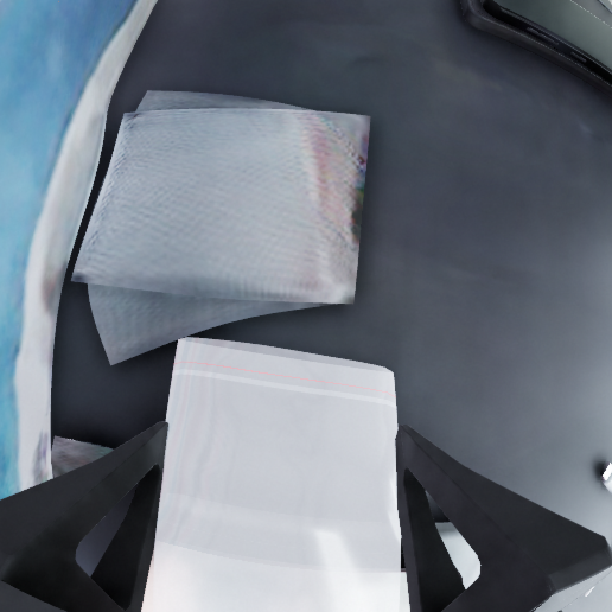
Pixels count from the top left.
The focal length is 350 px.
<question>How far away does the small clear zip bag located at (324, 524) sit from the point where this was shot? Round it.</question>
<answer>~0.09 meters</answer>
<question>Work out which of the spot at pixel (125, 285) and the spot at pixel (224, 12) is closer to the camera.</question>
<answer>the spot at pixel (125, 285)</answer>
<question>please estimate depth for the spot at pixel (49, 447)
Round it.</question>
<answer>~0.12 meters</answer>
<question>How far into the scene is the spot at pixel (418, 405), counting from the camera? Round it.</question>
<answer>~0.12 meters</answer>
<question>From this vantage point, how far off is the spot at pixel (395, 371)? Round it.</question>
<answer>~0.12 meters</answer>
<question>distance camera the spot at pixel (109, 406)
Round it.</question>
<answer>~0.12 meters</answer>
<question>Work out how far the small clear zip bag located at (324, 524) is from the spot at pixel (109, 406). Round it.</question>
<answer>~0.09 meters</answer>
